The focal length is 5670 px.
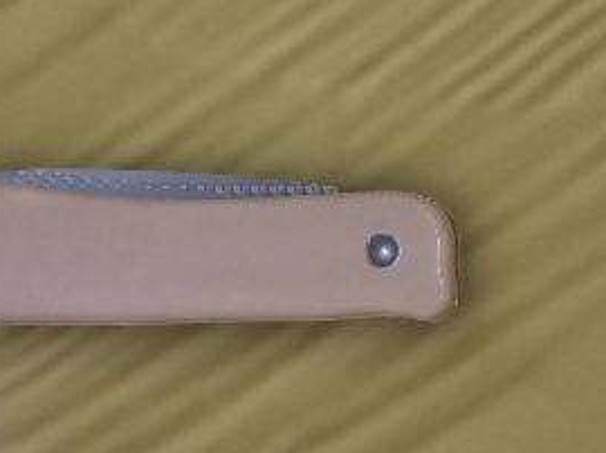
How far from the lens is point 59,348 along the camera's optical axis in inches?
36.81

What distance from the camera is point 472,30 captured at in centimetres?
91.7

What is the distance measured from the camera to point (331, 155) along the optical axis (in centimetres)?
92.3

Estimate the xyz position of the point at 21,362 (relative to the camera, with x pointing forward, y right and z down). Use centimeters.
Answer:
(93.7, -4.7, 2.2)

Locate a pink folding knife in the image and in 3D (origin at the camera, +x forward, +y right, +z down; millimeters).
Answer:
(113, 223), at (922, -31, -1)

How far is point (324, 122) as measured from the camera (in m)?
0.924

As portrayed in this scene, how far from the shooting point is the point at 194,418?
0.927 m

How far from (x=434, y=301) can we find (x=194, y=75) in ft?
0.194

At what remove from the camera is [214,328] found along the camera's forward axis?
0.927 metres

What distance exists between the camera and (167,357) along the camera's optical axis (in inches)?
36.59

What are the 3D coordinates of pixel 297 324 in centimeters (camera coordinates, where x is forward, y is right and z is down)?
(92.3, -0.1, 1.6)

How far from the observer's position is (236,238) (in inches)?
36.05
